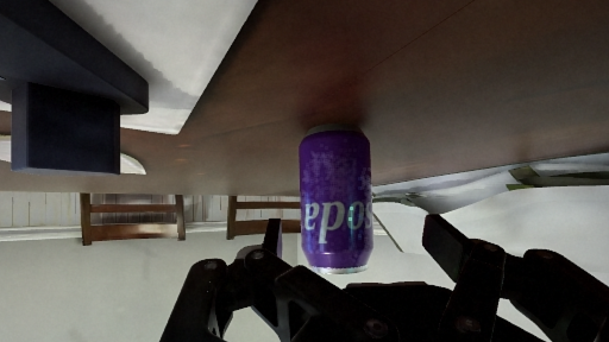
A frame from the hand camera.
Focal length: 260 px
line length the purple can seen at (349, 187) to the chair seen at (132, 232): 53.2 in
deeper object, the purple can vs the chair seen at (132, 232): The chair
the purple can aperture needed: 2.4 in
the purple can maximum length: 4.9 in
